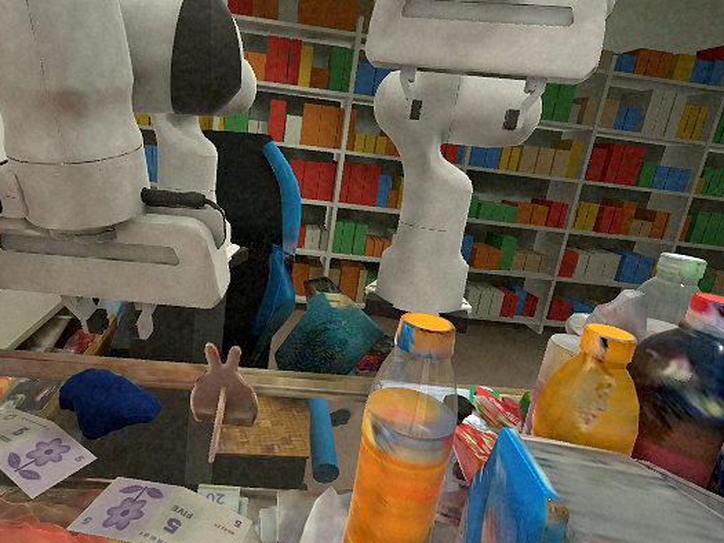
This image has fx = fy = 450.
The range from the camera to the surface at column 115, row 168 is 277mm.
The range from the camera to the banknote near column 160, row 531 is 333mm.
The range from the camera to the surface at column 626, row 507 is 274mm.
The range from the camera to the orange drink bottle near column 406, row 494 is 306mm.
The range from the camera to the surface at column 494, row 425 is 506mm.
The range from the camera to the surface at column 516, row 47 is 409mm.
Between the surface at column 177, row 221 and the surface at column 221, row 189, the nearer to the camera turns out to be the surface at column 177, row 221.
